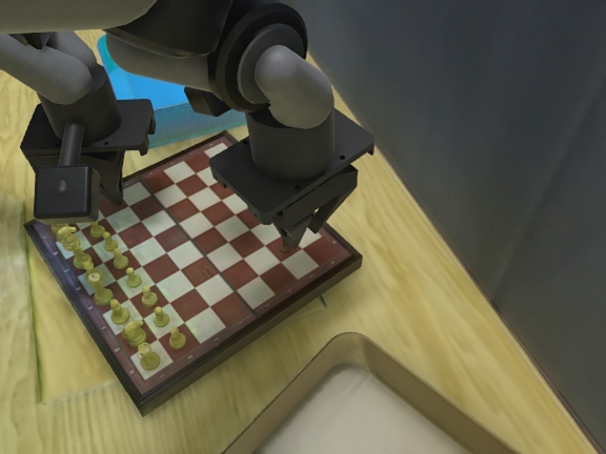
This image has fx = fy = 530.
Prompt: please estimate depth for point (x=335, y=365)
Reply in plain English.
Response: Approximately 44.9 centimetres.

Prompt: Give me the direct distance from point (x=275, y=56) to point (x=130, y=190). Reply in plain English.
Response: 35.5 centimetres

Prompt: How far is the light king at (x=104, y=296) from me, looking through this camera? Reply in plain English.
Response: Close to 46.6 centimetres.

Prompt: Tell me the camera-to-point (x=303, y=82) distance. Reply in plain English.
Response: Around 26.6 centimetres.

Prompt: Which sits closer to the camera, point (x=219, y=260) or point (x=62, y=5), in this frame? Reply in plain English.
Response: The nearer one is point (x=62, y=5).

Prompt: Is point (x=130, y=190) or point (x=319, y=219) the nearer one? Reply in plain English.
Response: Point (x=319, y=219), by the look of it.

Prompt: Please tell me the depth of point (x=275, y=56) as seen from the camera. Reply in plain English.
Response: Approximately 25.0 centimetres.

